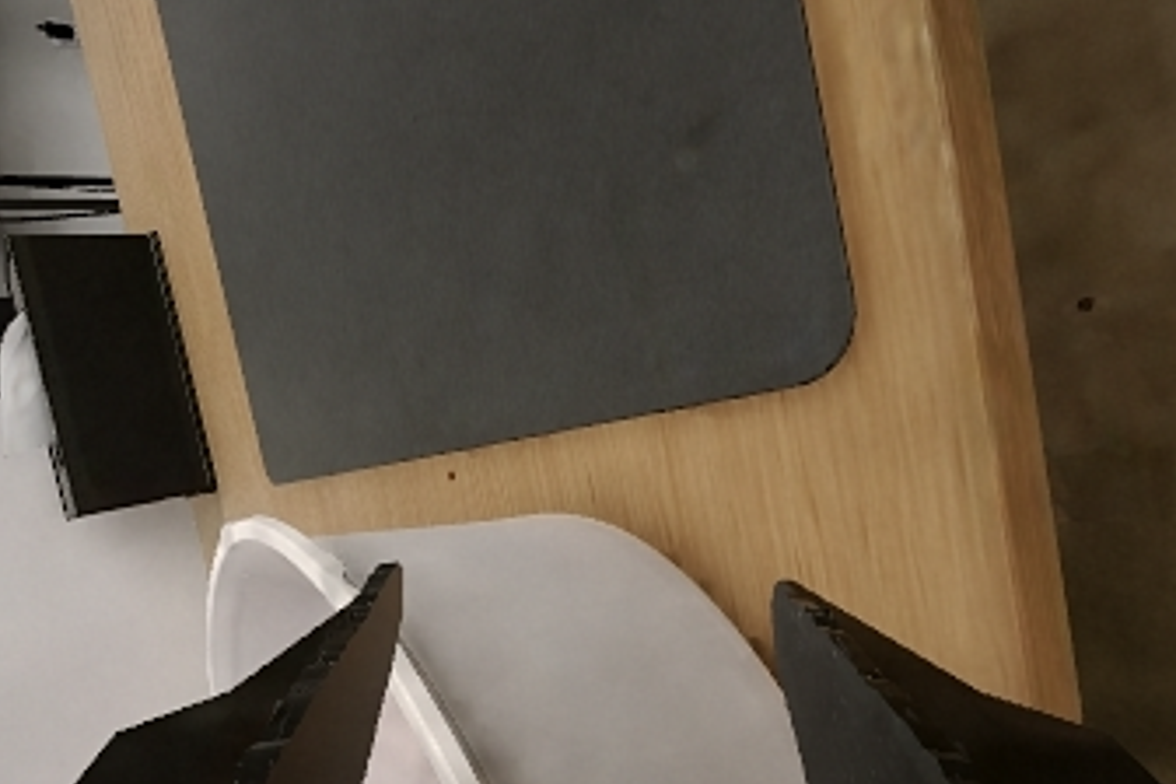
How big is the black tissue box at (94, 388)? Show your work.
Real size ≈ 20.0 cm
Opposite edges: (66, 235), (118, 510)
Apparent size = sqrt((118 - 66)^2 + (510 - 235)^2) = 280 px
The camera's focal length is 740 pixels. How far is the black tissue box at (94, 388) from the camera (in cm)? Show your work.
Distance from the camera = focal length * real size / apparent size = 740 * 20.0 / 280 = 52.9 cm
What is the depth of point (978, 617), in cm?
13.9
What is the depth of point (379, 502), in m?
0.344
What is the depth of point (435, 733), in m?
0.121
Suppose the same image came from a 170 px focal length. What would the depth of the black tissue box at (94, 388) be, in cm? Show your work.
Distance from the camera = focal length * real size / apparent size = 170 * 20.0 / 280 = 12.1 cm
